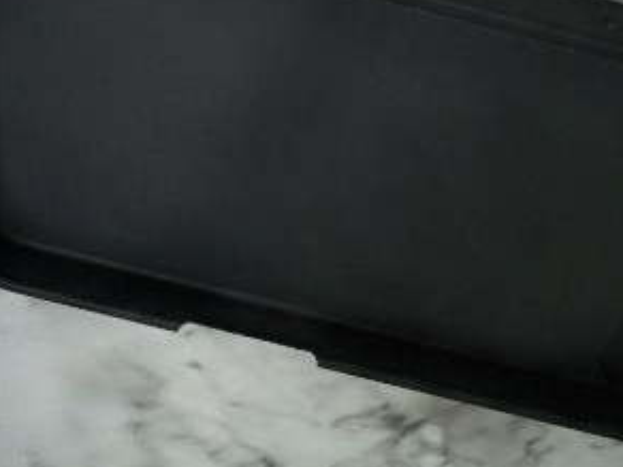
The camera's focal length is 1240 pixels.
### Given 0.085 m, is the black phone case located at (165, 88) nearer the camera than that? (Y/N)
N

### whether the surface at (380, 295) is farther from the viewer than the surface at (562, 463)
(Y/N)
N

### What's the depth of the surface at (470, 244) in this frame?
0.183 m or so.

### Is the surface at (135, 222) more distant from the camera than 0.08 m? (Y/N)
Y

